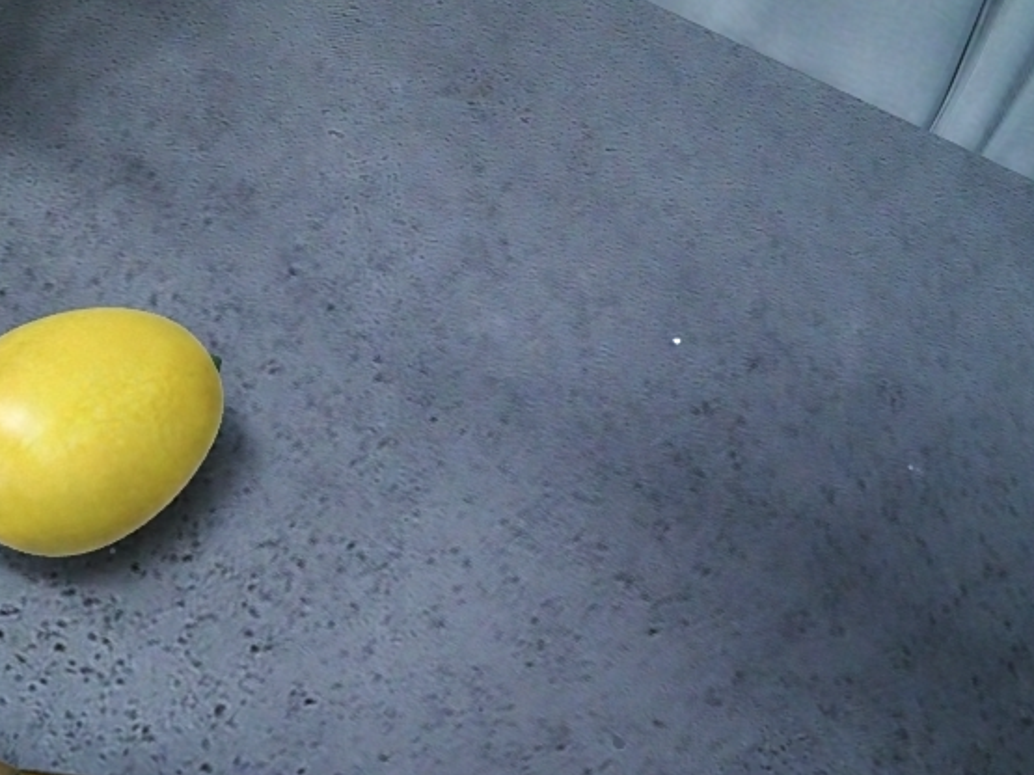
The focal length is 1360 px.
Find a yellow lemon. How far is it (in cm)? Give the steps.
Pixel: (97, 388)
Edge pixels: (6, 545), (140, 311)
Apparent size = √((140 - 6)² + (545 - 311)²) = 270 px
True size ≈ 7.6 cm
Depth = focal length × true size / apparent size = 1360 × 7.6 / 270 = 38.3 cm
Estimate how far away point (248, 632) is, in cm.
39.6
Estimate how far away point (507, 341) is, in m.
0.482
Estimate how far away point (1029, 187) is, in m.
0.586
